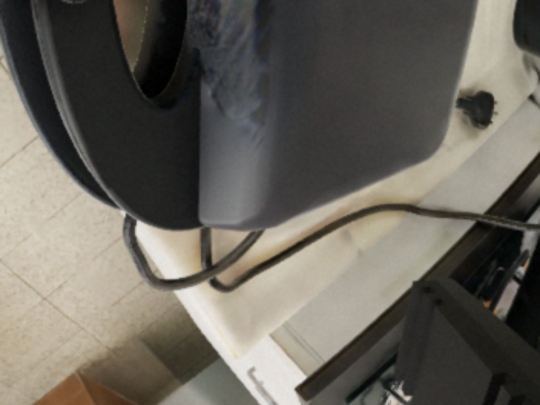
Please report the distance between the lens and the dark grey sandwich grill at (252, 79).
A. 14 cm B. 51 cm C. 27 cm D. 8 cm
A. 14 cm
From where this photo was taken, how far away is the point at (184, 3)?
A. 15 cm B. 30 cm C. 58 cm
A. 15 cm
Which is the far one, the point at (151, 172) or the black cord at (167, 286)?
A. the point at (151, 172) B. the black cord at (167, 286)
B. the black cord at (167, 286)
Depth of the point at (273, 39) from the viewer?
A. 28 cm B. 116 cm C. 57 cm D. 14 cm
D. 14 cm
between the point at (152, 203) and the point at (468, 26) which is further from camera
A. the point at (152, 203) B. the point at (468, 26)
B. the point at (468, 26)
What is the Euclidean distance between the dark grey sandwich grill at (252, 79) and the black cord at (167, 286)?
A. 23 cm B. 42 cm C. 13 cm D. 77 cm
C. 13 cm
